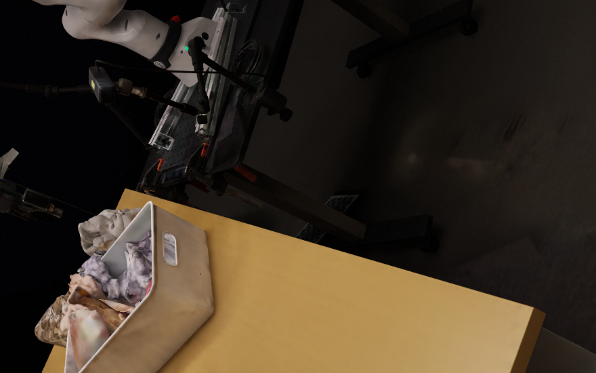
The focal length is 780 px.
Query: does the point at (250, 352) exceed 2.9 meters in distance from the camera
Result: No
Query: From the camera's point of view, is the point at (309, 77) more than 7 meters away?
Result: No
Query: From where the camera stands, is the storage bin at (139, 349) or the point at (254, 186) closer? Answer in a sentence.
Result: The storage bin at (139, 349) is closer to the camera.
